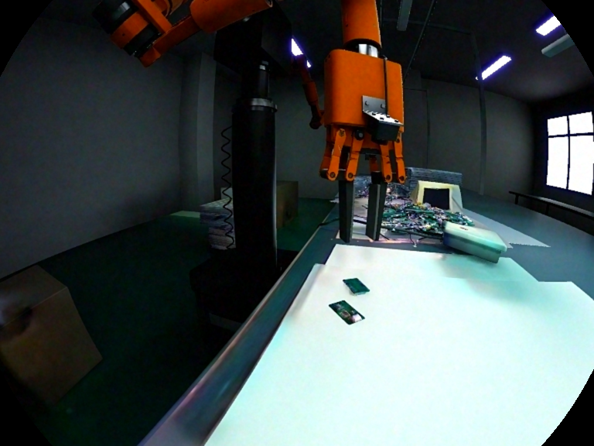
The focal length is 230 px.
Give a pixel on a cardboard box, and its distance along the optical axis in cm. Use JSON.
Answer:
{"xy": [77, 347], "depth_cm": 53.8}

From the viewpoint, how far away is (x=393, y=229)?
0.380 meters

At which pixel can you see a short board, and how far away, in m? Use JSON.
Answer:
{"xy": [358, 286], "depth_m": 0.218}

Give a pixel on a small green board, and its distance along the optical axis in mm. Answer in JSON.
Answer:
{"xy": [343, 312], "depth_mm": 178}

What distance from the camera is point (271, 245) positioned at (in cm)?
80.9

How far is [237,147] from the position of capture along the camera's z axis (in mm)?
699

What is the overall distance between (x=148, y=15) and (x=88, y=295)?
1794mm

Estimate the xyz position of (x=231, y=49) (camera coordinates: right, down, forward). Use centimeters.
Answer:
(-20.7, -54.7, 55.6)

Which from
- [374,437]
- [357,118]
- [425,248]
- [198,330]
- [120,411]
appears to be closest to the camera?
[374,437]

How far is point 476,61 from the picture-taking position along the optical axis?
3.387 ft

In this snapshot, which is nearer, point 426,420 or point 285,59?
point 426,420

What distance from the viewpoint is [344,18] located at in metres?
0.182

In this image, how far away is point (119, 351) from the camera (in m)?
0.745

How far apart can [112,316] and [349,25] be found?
1609 millimetres

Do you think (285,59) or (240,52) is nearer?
(240,52)

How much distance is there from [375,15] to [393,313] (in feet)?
1.030

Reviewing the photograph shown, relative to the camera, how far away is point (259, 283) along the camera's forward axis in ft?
2.554

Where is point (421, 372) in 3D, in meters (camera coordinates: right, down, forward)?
(0.080, 0.095, 0.109)

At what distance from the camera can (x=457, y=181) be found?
2.615ft

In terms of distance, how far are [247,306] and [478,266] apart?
60.1cm
